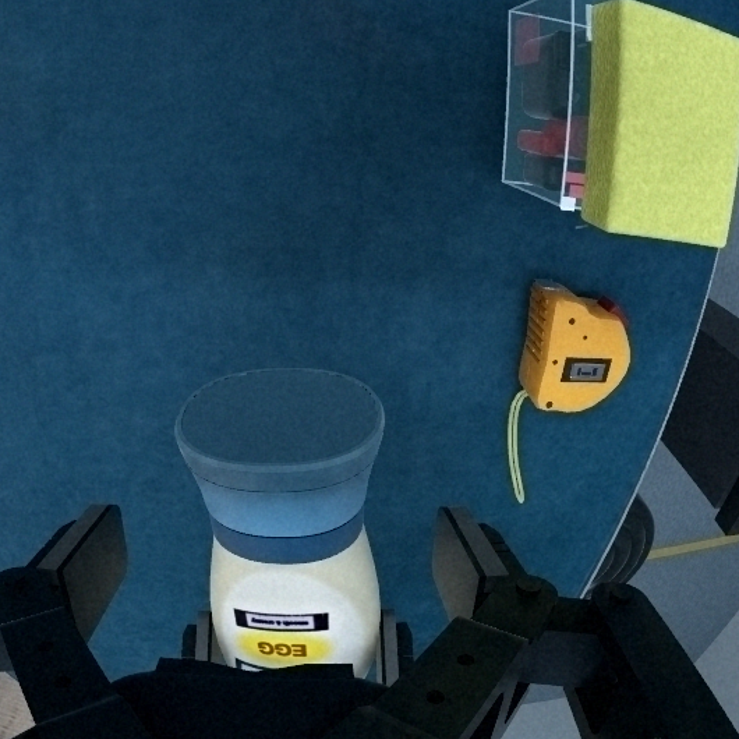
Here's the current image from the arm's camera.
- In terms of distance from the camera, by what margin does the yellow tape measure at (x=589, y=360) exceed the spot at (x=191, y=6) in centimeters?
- 8.0 cm
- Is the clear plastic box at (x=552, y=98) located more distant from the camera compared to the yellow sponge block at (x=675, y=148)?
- Yes
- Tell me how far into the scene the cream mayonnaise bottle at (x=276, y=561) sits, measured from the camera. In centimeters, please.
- 14.9 cm
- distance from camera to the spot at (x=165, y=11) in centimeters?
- 21.9 cm
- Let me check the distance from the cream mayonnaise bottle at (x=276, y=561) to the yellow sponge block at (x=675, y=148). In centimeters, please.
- 21.8 cm
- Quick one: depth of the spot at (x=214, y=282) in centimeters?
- 29.5 cm
